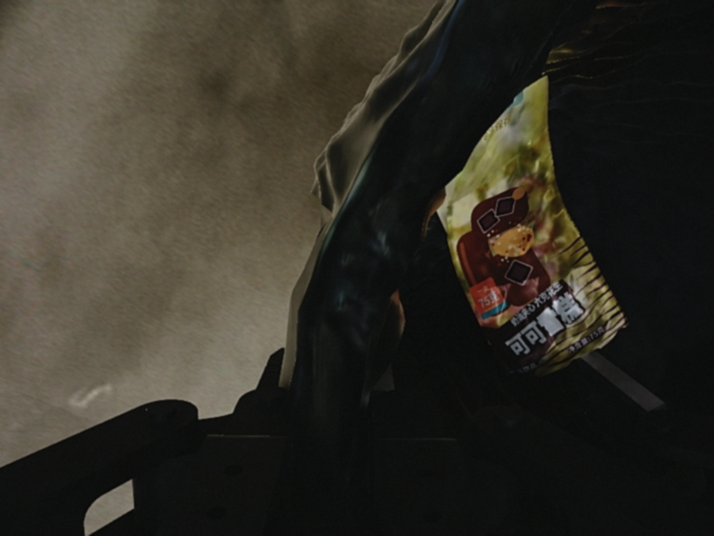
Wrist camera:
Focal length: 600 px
Along the camera's viewing axis, the spot at <454, 10> is 4 inches out.
Looking at the spot at <141, 118> and the spot at <697, 247>, the camera sits closer to the spot at <697, 247>.
Between the spot at <363, 169> and the spot at <189, 125>, the one closer to the camera is the spot at <363, 169>.
